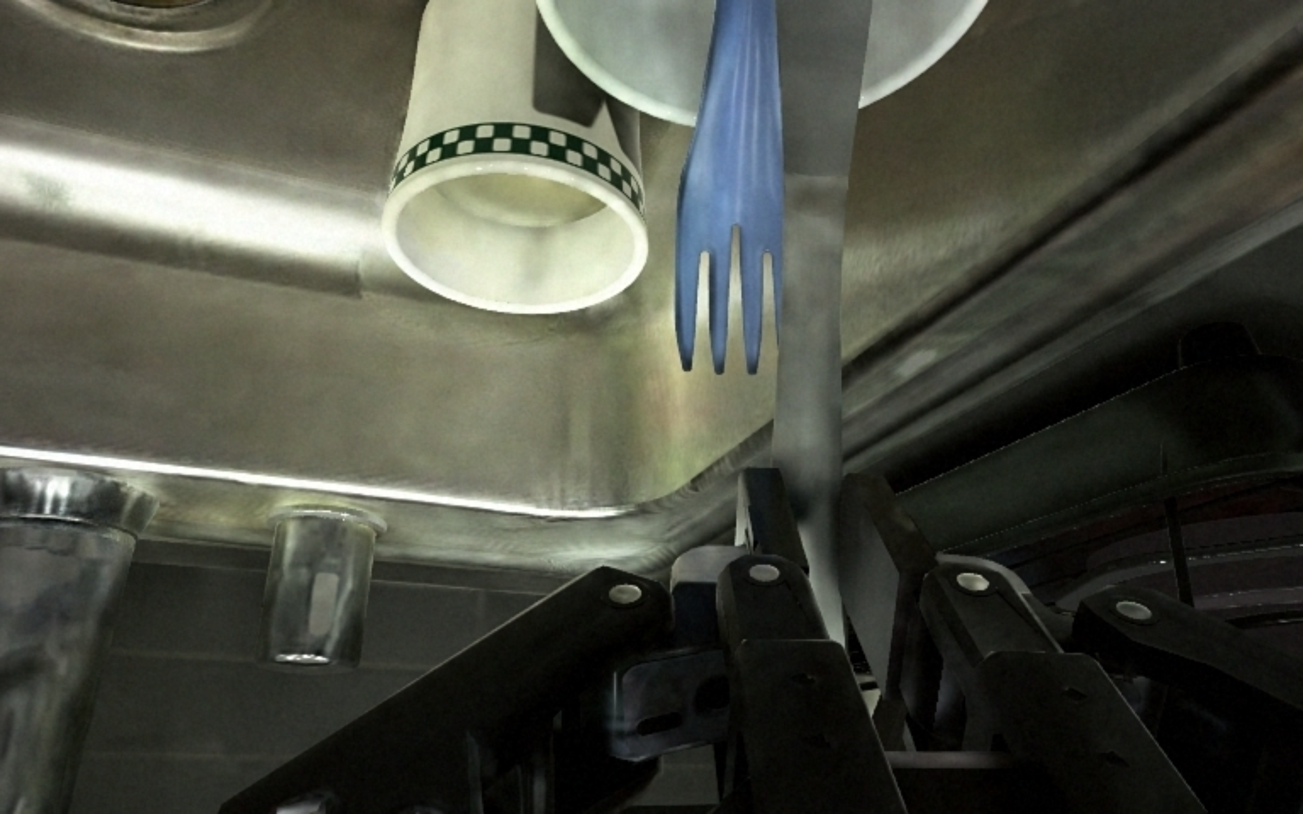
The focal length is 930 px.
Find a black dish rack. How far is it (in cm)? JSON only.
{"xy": [1181, 565], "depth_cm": 21.4}
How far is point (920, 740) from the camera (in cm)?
12.5
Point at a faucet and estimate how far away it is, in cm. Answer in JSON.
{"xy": [111, 502], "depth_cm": 35.7}
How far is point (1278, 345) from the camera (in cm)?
25.8
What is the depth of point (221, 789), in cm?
46.0
